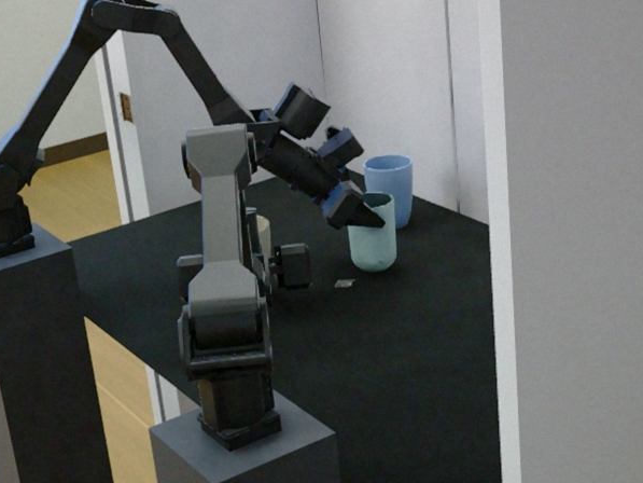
Euclidean the pale teal cup at (363, 242)–the surface at (263, 459): 0.69 meters
range to the surface at (595, 205): 1.03 meters
front-most of the surface at (390, 68), the surface at (30, 405): the surface at (30, 405)
distance the surface at (18, 309) to the surface at (42, 427): 0.19 meters
